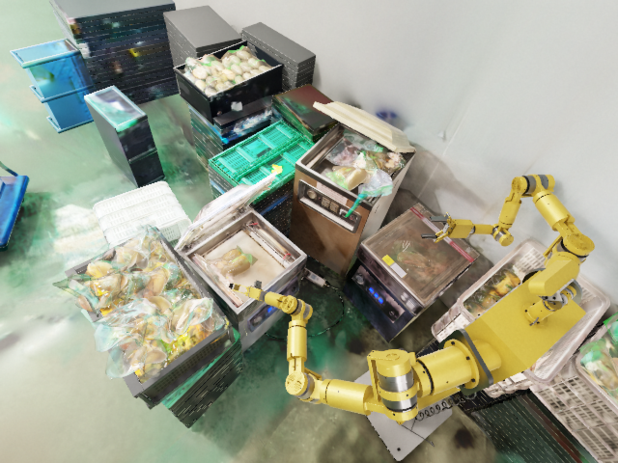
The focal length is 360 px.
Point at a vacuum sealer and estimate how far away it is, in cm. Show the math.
Position in the image: (384, 292)
Opposite edges: (373, 234), (435, 300)
Span in pixels = sqrt((435 - 373)^2 + (300 - 234)^2) = 91 px
Actual span: about 45.3 cm
Distance from the camera = focal length * actual span / span in pixels = 360 * 45.3 / 91 = 179.2 cm
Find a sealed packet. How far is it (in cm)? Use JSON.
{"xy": [594, 350], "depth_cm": 137.3}
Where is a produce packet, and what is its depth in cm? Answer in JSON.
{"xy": [352, 177], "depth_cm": 186.2}
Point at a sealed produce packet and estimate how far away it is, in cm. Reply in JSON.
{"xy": [235, 262], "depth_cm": 171.0}
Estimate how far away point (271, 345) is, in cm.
216.2
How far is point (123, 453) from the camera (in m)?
1.765
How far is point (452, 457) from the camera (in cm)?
192.4
